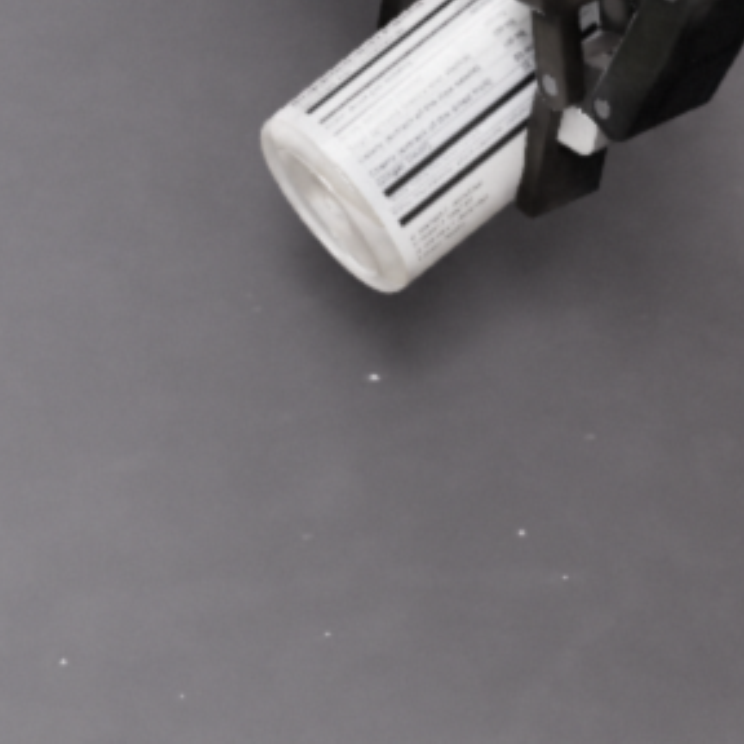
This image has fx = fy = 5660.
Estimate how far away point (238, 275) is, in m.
1.38
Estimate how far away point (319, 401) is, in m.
1.35
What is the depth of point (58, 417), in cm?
134.7
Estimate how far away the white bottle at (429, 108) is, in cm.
131.0
